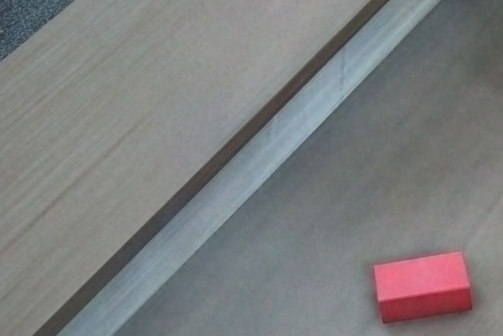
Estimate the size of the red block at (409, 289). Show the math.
Actual size ≈ 6.1 cm
Opposite edges: (376, 295), (468, 280)
Apparent size = sqrt((468 - 376)^2 + (295 - 280)^2) = 93 px
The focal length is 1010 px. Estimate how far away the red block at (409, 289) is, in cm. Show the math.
Depth = focal length * actual size / apparent size = 1010 * 6.1 / 93 = 66.2 cm
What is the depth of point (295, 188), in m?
0.775
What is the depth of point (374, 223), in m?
0.740
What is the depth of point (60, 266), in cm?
59.9
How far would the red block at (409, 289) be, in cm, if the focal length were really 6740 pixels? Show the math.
Depth = focal length * actual size / apparent size = 6740 * 6.1 / 93 = 442.1 cm
